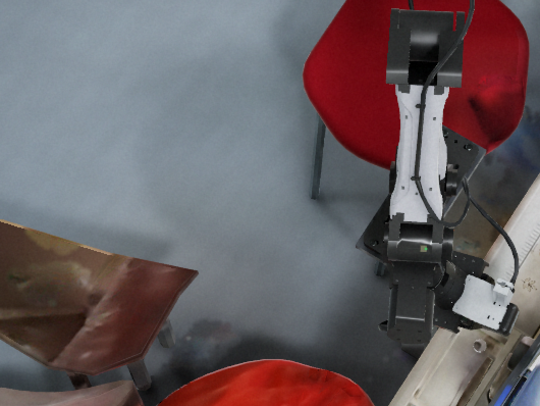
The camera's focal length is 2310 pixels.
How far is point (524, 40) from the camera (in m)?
3.54
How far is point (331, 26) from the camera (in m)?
3.55
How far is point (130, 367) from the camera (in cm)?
367.6
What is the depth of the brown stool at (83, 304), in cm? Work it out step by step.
True size ≈ 20.0 cm
Edges: (66, 372), (98, 249)
Size in the image = sqrt((98 - 66)^2 + (372 - 249)^2) = 127 px
Distance from the camera = focal length * true size / size in the image = 2310 * 20.0 / 127 = 363.8 cm
